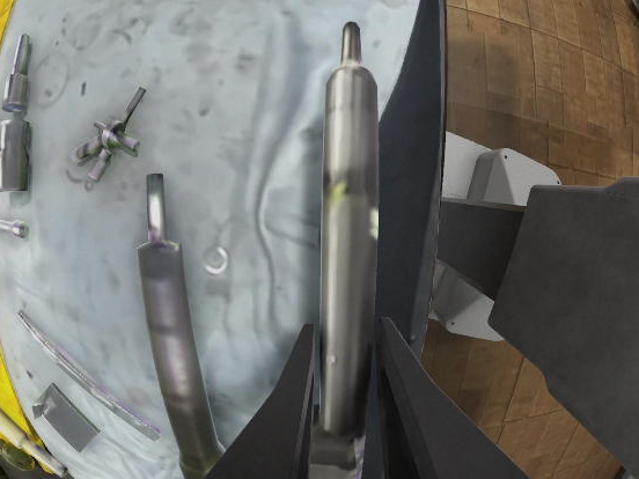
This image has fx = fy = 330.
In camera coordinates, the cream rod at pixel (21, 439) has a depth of 14.0 cm.
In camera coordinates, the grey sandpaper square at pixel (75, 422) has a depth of 14.1 cm.
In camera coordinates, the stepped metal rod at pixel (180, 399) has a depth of 11.9 cm.
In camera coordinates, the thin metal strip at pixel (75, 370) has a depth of 13.2 cm.
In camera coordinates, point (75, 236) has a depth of 12.6 cm.
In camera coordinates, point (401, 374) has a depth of 7.4 cm.
